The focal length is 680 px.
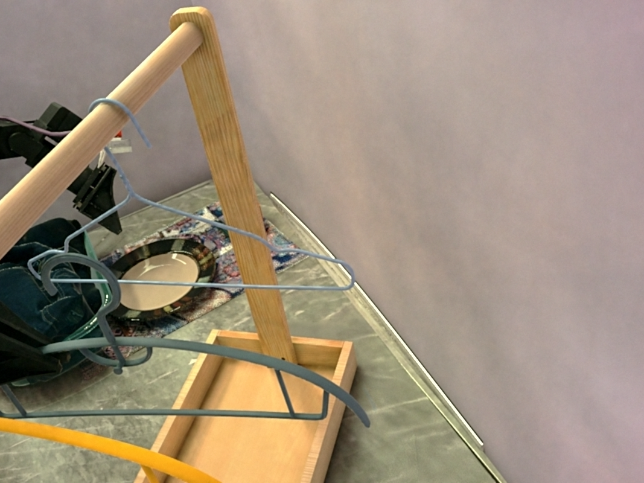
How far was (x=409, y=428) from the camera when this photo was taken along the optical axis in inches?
37.50

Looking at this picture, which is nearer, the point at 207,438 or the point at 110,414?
the point at 110,414

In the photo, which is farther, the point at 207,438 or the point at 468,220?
the point at 207,438

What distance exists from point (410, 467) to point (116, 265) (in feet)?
2.343

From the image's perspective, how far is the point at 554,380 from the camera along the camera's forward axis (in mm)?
657

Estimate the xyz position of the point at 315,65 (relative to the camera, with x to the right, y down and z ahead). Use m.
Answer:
(-0.009, -0.244, 0.939)

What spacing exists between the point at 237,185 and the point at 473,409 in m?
0.424

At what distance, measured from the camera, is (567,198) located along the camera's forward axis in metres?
0.524

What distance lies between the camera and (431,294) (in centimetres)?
87.2

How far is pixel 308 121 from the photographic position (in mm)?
1071

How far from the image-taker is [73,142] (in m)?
0.537

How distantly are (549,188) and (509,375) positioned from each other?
11.03 inches

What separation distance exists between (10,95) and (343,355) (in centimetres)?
83.0

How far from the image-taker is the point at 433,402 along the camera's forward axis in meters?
1.000

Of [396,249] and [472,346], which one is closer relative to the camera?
[472,346]

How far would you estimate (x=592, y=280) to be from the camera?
536 millimetres

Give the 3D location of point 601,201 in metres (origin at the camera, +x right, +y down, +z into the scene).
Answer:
(0.200, -0.028, 0.489)
